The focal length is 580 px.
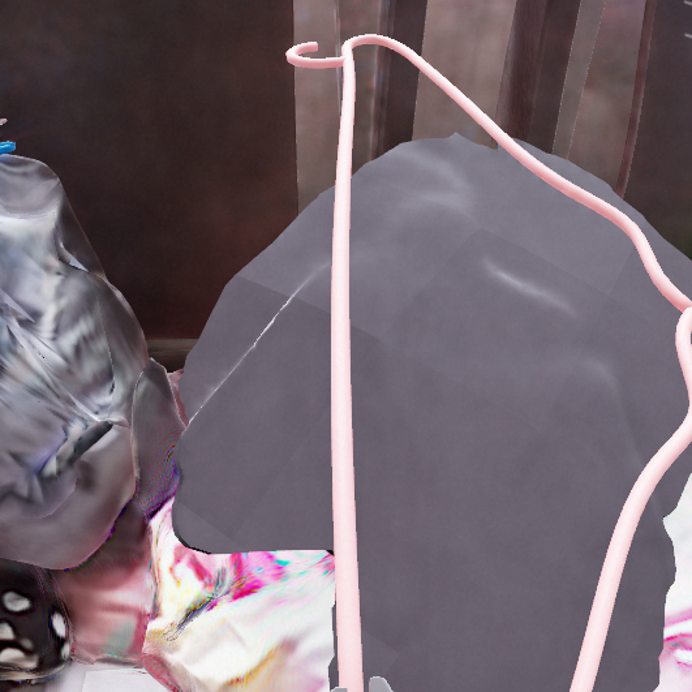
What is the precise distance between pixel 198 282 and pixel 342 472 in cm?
49.8

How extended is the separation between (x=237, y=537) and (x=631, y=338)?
23.8 cm

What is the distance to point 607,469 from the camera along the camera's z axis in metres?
0.245

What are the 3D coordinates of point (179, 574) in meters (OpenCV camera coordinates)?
(-0.114, 0.151, 0.355)

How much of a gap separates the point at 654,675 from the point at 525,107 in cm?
50.4

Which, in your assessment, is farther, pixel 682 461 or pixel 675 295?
pixel 682 461

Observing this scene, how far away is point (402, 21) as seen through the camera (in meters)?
0.457

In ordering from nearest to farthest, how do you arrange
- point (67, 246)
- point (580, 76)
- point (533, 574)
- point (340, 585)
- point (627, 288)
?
1. point (340, 585)
2. point (533, 574)
3. point (627, 288)
4. point (67, 246)
5. point (580, 76)

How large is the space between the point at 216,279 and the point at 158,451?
221 millimetres

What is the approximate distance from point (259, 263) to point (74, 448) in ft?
0.723

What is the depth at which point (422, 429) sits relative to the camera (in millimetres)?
255

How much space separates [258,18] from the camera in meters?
0.455

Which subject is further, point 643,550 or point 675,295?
point 643,550

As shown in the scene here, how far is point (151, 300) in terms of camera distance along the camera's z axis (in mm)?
610

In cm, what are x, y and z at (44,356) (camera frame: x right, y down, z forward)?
(-21.7, -0.1, 37.9)

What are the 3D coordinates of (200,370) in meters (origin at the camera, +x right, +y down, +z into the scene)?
(-0.075, 0.011, 0.291)

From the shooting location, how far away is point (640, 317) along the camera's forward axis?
0.312m

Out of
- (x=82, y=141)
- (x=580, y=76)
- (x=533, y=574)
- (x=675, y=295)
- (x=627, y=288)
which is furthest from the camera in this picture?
(x=580, y=76)

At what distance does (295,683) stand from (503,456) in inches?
6.04

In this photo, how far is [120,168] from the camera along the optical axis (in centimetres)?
52.3

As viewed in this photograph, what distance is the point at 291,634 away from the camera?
10.29 inches

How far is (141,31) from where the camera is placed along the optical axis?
44.8 centimetres

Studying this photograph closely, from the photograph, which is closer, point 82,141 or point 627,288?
point 627,288
